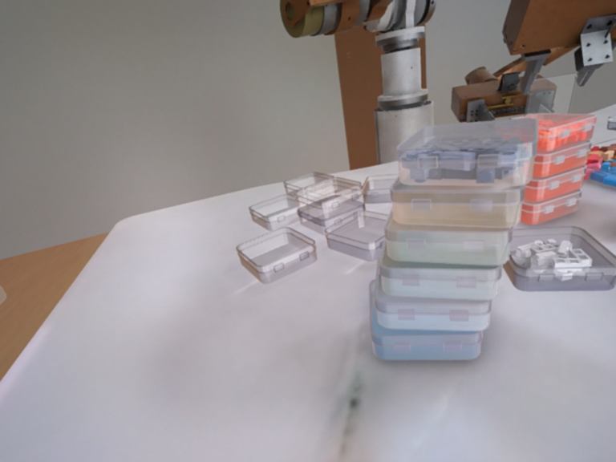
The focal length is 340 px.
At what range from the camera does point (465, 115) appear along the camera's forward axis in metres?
0.628

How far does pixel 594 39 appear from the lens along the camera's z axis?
0.359 metres

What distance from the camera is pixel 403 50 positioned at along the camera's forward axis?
33.55 inches

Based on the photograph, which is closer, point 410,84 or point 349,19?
point 349,19

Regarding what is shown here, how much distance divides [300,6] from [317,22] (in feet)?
0.098

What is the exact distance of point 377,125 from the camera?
37.64 inches

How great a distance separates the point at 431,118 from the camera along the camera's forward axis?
0.916 m

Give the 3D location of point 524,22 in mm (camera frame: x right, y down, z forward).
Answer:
(226, -218, 352)

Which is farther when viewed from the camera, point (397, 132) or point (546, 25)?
point (397, 132)

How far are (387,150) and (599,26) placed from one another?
60.4 cm

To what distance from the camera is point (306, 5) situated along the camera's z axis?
0.392 metres

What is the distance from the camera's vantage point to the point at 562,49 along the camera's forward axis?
0.707 meters

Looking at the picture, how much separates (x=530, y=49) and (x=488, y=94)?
24.8 centimetres

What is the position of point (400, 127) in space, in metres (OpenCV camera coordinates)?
(0.248, -0.278, 0.903)

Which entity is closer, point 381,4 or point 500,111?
point 381,4

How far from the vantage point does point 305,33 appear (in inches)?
16.94

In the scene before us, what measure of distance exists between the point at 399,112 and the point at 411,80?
87 mm

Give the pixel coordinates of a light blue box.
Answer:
(403, 341)
